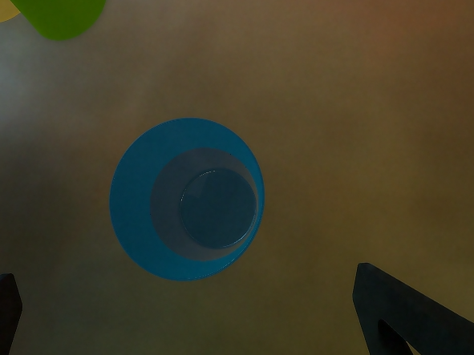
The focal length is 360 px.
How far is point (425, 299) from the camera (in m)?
0.081
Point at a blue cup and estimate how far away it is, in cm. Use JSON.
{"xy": [188, 167], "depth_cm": 22.1}
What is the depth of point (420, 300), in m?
0.080
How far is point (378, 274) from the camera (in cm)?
9.4
